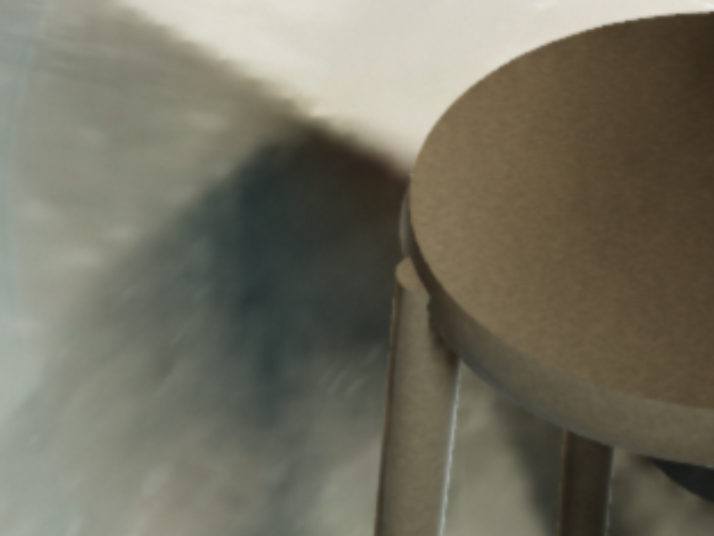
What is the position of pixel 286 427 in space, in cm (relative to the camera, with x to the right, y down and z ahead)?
(-5.0, 11.4, 138.8)

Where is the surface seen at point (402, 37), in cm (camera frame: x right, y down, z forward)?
(4.2, -21.3, 178.8)

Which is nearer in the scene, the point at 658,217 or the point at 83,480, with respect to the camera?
the point at 658,217

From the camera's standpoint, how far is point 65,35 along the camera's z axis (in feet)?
6.010

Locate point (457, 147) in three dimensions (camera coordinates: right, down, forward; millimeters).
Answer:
(45, -55, 877)

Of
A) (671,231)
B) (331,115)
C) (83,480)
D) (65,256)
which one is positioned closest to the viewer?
(671,231)

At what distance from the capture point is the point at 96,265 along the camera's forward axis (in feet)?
5.089

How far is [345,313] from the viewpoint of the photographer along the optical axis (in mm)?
1483

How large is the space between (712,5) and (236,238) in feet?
1.752

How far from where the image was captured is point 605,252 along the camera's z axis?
810mm

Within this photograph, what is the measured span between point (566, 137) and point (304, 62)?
910 millimetres

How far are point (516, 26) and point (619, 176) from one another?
95.8 centimetres

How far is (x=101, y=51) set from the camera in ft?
5.922

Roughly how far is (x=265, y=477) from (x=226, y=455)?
0.123 ft

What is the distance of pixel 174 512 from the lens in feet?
4.366

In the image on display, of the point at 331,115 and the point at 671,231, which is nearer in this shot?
the point at 671,231

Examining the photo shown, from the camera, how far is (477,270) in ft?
2.645

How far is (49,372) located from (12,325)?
0.068 metres

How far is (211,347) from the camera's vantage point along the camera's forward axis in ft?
4.798

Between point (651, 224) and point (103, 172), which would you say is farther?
point (103, 172)

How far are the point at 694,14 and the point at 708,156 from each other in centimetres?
12.1

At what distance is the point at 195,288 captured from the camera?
1.520m

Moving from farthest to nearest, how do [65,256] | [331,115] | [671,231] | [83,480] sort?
1. [331,115]
2. [65,256]
3. [83,480]
4. [671,231]
